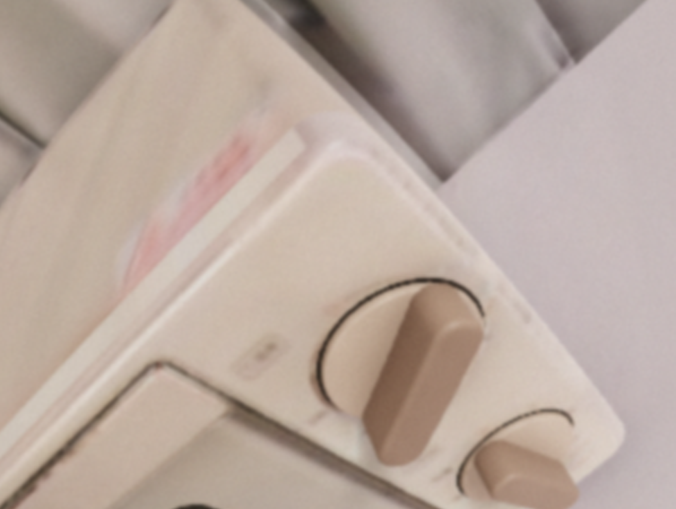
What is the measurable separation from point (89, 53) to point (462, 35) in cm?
21.0

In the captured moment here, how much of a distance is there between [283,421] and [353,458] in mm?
29

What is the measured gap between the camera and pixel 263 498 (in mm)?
173

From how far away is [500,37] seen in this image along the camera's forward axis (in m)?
0.371

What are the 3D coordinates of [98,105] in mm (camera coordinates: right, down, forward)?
(-104, -68, 269)

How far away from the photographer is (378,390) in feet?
0.501

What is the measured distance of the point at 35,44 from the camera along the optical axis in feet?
0.981

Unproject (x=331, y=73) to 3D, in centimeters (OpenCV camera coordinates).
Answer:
(-0.2, -10.5, 37.0)

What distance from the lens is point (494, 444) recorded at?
0.605 ft

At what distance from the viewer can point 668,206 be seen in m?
0.296

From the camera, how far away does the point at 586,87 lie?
0.375 m

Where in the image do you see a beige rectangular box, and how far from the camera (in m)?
(369,369), 0.152 m

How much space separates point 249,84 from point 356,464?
0.357 ft

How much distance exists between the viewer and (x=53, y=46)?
30.3 cm

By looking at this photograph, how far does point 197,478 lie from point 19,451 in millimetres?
47
